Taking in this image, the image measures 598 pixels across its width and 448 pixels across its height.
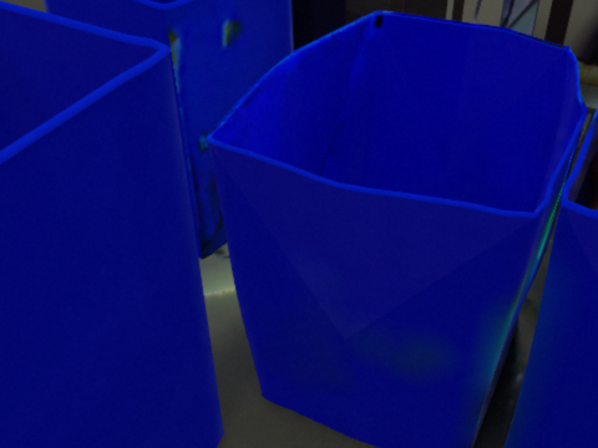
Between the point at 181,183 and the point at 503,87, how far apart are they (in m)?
0.856

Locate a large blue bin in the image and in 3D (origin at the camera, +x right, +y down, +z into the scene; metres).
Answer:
[395, 301], at (0.174, 0.141, 1.210)

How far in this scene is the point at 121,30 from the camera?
1776mm

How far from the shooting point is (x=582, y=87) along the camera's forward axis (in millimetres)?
2743

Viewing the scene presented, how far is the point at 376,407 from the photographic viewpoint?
1.457 metres

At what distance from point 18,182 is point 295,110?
0.786 metres

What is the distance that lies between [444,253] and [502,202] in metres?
0.691

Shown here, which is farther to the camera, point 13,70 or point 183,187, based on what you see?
point 13,70

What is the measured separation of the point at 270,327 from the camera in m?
1.448

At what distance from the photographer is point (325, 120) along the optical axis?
1.618 meters

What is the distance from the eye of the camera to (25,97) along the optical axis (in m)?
1.269

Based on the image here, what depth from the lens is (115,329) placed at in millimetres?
1088

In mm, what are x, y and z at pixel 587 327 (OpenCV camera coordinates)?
(489, 176, 1129)

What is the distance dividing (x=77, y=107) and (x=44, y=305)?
0.273 m

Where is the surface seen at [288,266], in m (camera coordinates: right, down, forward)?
(-0.020, 0.082, 1.280)

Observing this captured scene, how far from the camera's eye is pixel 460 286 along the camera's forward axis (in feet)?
3.721

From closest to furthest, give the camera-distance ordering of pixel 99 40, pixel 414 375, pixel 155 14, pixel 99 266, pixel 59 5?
pixel 99 266 < pixel 99 40 < pixel 414 375 < pixel 155 14 < pixel 59 5
